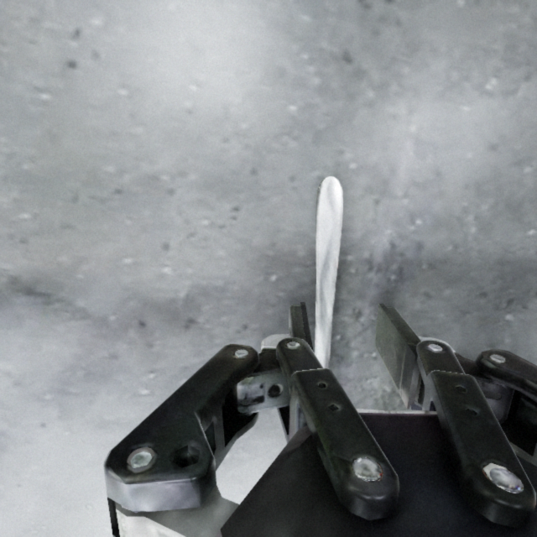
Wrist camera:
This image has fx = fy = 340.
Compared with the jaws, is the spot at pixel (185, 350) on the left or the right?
Looks like left.
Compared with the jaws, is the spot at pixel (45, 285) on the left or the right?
Looks like left.
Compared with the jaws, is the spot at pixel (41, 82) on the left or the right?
Looks like left.
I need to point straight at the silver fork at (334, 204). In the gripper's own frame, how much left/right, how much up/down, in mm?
Move 5 millimeters to the left and 57 millimeters up.
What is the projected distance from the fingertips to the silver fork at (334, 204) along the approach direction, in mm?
That'd be 6 millimeters.
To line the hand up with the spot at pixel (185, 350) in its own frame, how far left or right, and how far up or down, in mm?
To center the spot at pixel (185, 350) on the tool axis, the gripper moves 79 millimeters to the left and 20 millimeters down.
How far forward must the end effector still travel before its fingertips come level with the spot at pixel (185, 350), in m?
Roughly 0.006 meters.
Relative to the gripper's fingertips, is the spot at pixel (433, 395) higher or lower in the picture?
The spot at pixel (433, 395) is lower in the picture.
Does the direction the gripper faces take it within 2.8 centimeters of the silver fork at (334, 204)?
no
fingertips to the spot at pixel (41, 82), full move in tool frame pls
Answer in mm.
The fingertips will meet the spot at pixel (41, 82) after a gripper-frame move of 132 millimeters to the left, 108 millimeters up and 7 millimeters forward.
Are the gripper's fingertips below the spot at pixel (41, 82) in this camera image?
Yes.
